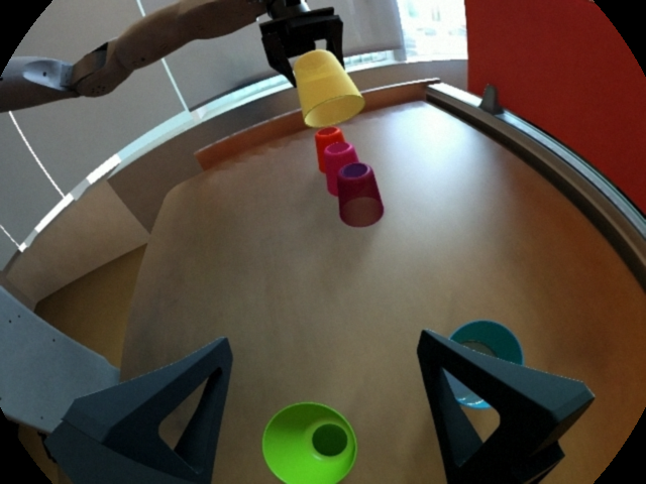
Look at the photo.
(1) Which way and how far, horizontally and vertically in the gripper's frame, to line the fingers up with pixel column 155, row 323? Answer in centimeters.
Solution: Left 29.8 cm, then down 17.8 cm.
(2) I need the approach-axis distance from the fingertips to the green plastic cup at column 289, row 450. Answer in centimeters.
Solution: Approximately 2.1 cm.
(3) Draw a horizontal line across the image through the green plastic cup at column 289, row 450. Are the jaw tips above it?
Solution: Yes.
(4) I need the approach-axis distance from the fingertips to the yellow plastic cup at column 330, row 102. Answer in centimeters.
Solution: Approximately 25.9 cm.
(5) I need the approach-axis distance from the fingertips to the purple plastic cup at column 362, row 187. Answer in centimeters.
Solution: Approximately 27.1 cm.
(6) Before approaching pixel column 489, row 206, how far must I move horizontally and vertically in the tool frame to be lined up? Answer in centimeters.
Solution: Right 28.9 cm, then up 2.0 cm.
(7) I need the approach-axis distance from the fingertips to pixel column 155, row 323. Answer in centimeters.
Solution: Approximately 21.9 cm.
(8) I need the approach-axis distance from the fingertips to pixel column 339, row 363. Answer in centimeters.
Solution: Approximately 12.3 cm.
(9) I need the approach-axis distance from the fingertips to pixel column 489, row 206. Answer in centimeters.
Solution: Approximately 27.3 cm.
